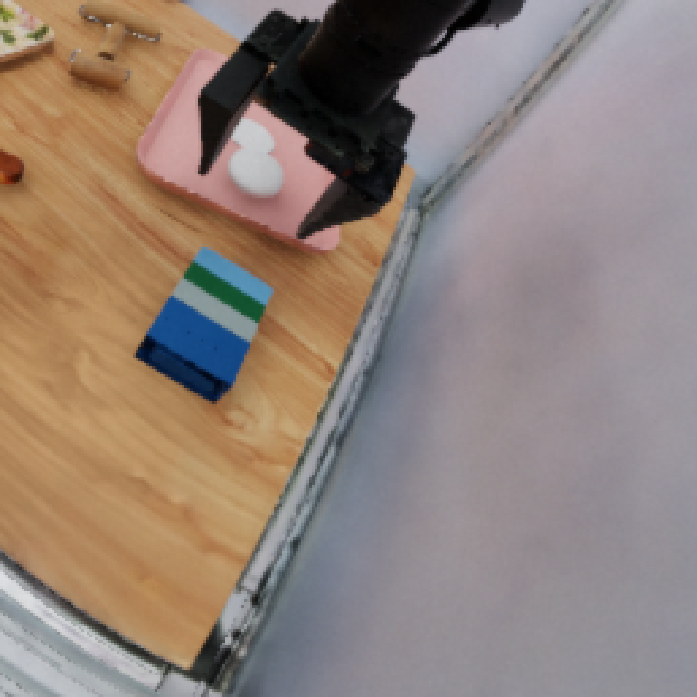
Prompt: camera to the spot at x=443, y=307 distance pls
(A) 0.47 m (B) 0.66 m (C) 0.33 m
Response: (A) 0.47 m

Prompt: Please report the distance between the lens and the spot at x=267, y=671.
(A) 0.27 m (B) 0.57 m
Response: (A) 0.27 m

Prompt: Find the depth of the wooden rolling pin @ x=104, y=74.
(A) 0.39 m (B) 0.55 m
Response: (A) 0.39 m

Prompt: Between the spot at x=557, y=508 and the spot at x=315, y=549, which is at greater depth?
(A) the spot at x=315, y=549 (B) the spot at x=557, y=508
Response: (A) the spot at x=315, y=549

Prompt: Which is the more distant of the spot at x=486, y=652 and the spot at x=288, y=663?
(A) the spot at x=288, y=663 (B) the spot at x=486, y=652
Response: (A) the spot at x=288, y=663

